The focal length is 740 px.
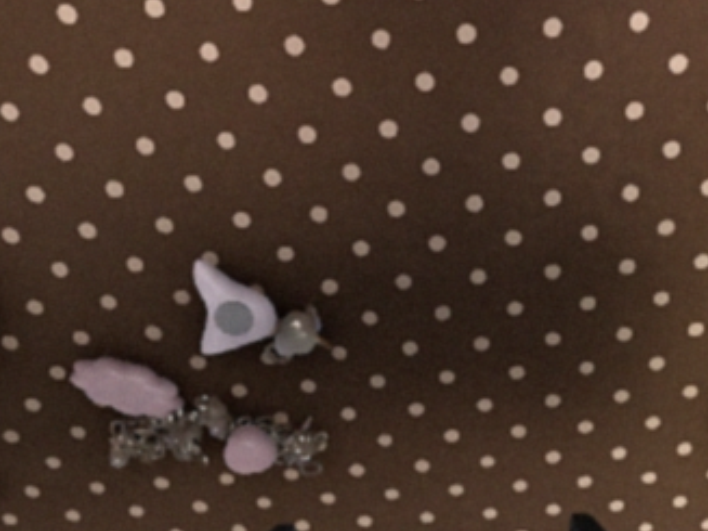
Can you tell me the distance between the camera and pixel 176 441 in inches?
7.34

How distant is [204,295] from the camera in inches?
6.69

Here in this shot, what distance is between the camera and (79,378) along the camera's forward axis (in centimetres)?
18.4

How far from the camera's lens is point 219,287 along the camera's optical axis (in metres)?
0.169

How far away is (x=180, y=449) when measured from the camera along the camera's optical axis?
0.626 ft

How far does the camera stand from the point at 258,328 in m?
0.172

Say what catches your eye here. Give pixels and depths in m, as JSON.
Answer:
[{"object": "triangular trinket", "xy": [250, 313], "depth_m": 0.170}, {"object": "charm bracelet", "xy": [156, 397], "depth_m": 0.184}]

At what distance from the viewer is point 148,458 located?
0.191 metres

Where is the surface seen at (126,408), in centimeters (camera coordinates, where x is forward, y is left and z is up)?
(18.5, 5.3, -3.4)

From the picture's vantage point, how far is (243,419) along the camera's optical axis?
18.6cm

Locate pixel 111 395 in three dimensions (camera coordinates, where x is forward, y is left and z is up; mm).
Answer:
(184, 56, -30)
